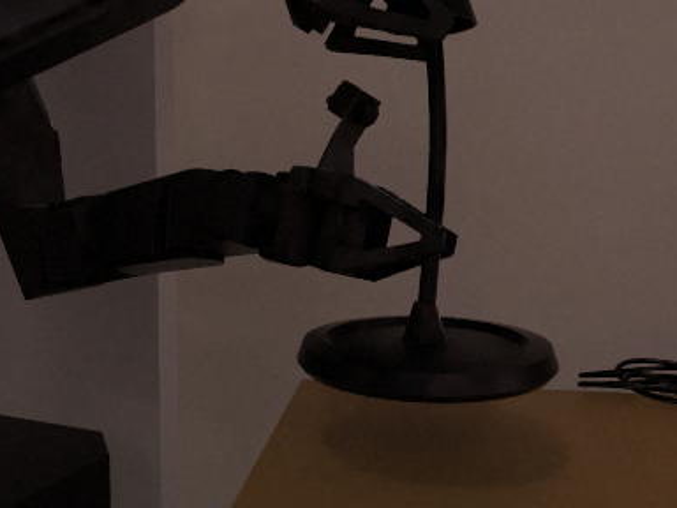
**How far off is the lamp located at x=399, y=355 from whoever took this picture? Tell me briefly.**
Roughly 15.5 inches.

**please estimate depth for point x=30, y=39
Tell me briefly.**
I'd estimate 15.5 inches.

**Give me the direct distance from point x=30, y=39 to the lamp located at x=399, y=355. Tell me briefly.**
The distance is about 11.4 inches.

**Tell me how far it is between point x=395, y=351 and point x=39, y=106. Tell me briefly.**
About 22.5 inches apart.

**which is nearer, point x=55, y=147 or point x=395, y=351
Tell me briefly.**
Closer: point x=395, y=351

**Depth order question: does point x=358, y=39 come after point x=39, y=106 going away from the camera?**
No

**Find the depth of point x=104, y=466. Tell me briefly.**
32.6 inches or so.

